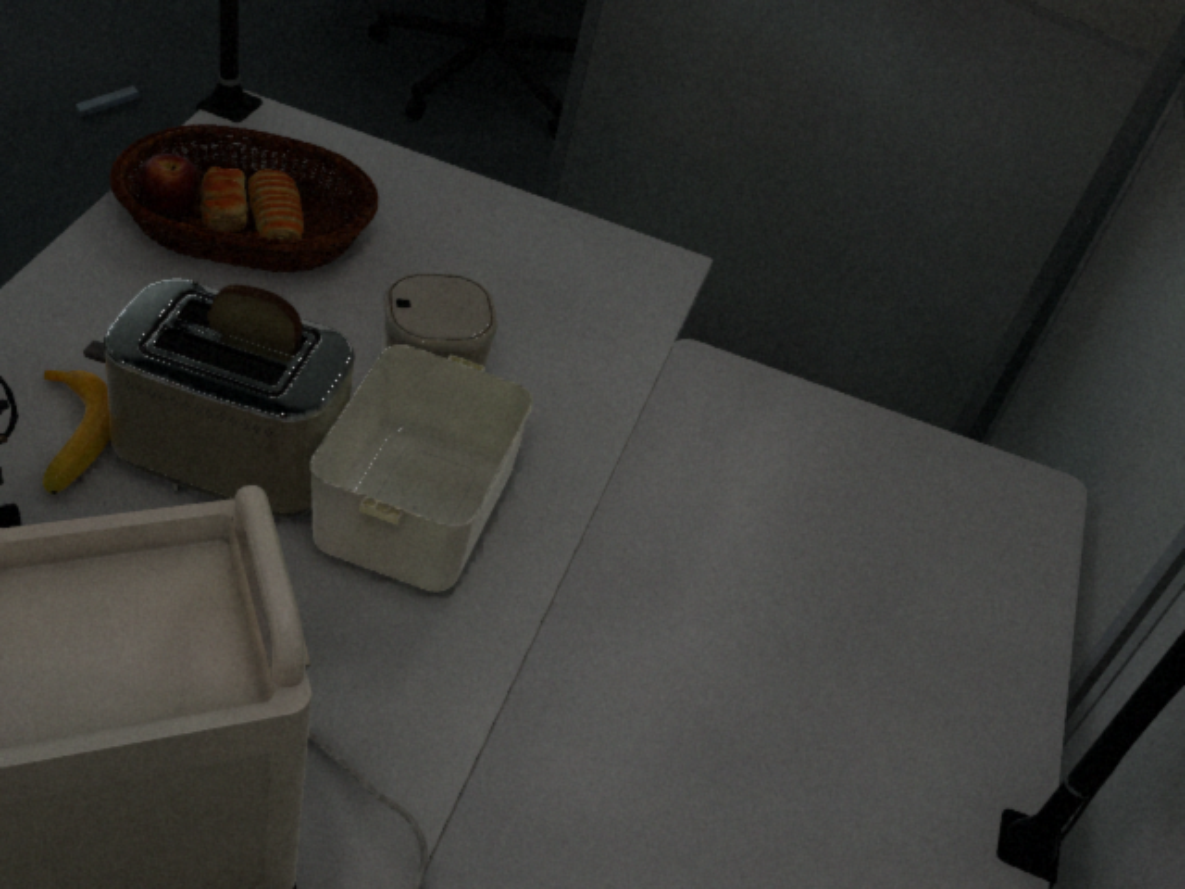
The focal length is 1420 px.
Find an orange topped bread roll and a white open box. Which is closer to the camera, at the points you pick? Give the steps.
Orange topped bread roll: at (228, 200), depth ≈ 191.0 cm
White open box: at (439, 423), depth ≈ 172.0 cm
Compare the depths: 172.0 < 191.0
Answer: white open box
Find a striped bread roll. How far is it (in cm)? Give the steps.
Location: (286, 221)
Edge pixels: (251, 209), (299, 200)
Apparent size = √((299 - 251)² + (209 - 200)²) = 49 px
Real size ≈ 6.5 cm
Distance = focal length · real size / apparent size = 1420 · 6.5 / 49 = 188.4 cm
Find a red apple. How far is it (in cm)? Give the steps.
Location: (169, 175)
Edge pixels: (169, 154), (169, 216)
Apparent size = 216 - 154 = 62 px
Real size ≈ 8.5 cm
Distance = focal length · real size / apparent size = 1420 · 8.5 / 62 = 194.7 cm
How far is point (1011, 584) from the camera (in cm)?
175.5
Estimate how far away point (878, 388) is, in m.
2.801
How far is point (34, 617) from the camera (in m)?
0.956
